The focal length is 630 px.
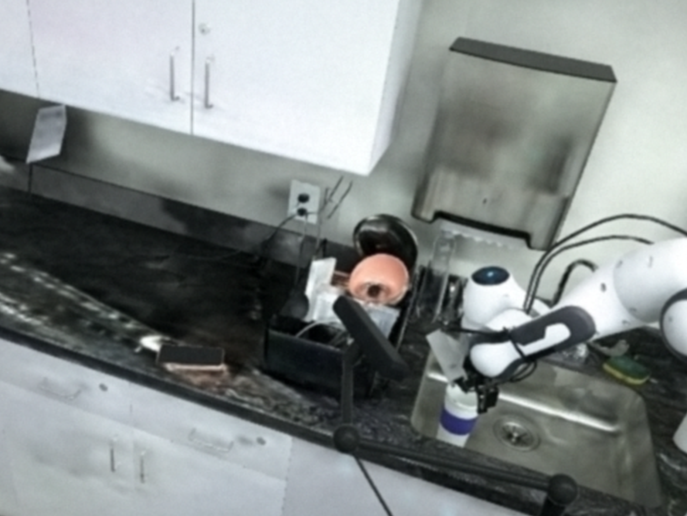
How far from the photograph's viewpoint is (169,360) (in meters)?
1.402

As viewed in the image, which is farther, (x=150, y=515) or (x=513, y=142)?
(x=150, y=515)

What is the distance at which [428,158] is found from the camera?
1.419m

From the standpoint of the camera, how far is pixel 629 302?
0.922 meters

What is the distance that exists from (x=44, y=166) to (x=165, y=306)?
72.6 centimetres

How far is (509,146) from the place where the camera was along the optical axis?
1341mm

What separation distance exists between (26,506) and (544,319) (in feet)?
5.307

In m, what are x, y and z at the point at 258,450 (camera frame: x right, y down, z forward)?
(-0.192, 0.432, 1.398)

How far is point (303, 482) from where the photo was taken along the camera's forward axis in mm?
1407

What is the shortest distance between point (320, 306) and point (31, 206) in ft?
3.683

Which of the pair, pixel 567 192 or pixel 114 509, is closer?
pixel 567 192

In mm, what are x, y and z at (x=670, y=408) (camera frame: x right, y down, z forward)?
(782, 363, 1544)

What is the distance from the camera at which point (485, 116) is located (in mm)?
1330

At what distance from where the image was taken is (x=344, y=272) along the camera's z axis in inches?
71.63

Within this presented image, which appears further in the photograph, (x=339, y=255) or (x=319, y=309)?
(x=339, y=255)

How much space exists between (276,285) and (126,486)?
0.664 m

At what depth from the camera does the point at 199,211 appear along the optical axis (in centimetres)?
186.1

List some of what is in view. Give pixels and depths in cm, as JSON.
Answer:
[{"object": "green yellow sponge", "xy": [629, 370], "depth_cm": 162.0}, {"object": "pink bowl", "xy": [371, 265], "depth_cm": 156.5}, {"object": "dark grey block", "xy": [186, 353], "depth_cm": 143.2}]
